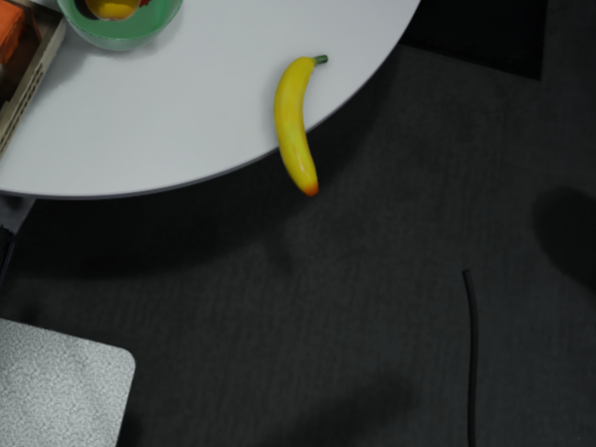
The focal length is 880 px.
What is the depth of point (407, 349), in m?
1.728
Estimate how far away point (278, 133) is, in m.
1.044
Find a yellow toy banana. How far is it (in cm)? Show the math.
Position in the image: (294, 147)
Edges: (293, 181), (302, 56)
Size in pixels = √((302 - 293)² + (181 - 56)²) = 125 px
True size ≈ 15.7 cm
Depth = focal length × true size / size in pixels = 880 × 15.7 / 125 = 110.5 cm
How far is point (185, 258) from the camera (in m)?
1.745
